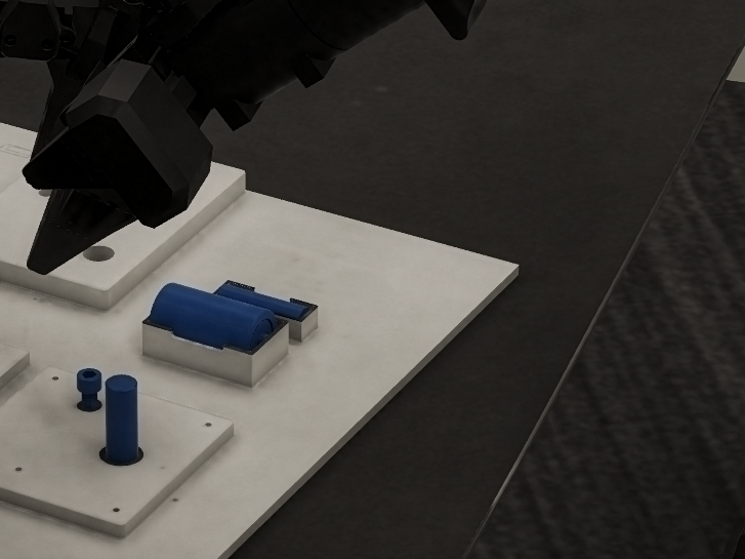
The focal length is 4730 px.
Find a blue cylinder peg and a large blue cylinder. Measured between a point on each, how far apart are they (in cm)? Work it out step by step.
Blue cylinder peg: at (118, 442), depth ~ 233.8 cm
Large blue cylinder: at (197, 323), depth ~ 243.0 cm
Difference across the image ~ 6.7 cm
Depth difference = 243.0 - 233.8 = 9.2 cm
Straight-line distance = sqrt(difference across the image**2 + depth difference**2) = sqrt(6.7**2 + 9.2**2) = 11.4 cm
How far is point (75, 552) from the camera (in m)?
2.29
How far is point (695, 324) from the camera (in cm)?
394.4
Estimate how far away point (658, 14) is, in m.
2.81
